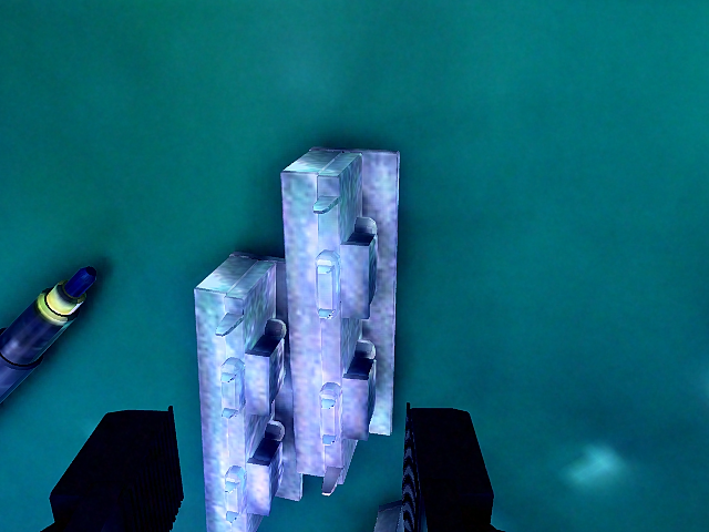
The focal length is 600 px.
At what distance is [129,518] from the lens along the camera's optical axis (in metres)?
0.071

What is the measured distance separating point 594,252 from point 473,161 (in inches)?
1.53

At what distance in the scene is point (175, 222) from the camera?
0.581 ft

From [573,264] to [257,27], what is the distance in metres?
0.100

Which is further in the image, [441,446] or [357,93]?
[357,93]

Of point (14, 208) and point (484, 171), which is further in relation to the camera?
point (14, 208)

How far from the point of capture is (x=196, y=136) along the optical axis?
165 mm

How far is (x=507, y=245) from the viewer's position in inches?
6.19

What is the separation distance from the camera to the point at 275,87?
6.10 inches

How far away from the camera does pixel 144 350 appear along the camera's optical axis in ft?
0.652

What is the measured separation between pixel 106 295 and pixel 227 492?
73mm

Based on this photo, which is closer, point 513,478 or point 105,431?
point 105,431

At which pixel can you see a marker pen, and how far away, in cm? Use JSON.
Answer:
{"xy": [19, 346], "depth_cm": 19.0}

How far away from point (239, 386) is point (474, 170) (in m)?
0.082

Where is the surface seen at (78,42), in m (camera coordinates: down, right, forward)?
(-0.060, -0.074, 0.162)

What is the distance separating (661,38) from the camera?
0.430ft

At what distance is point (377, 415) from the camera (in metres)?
0.184

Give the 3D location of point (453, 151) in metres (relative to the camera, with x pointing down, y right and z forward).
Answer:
(-0.029, 0.025, 0.151)
